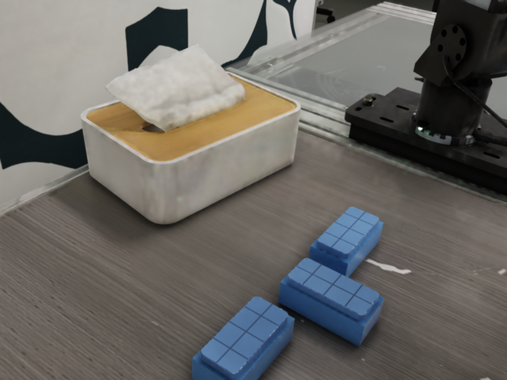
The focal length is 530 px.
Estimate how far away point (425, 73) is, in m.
0.498
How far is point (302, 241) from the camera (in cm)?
43.5
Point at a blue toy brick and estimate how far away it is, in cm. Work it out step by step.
Location: (312, 285)
Endpoints: (287, 274), (375, 323)
Span in the image = √((375 - 287)² + (323 - 274)²) = 101 px
Real span ≈ 6.6 cm
Depth = focal length × real span / span in the image = 530 × 6.6 / 101 = 34.6 cm
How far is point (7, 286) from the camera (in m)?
0.374
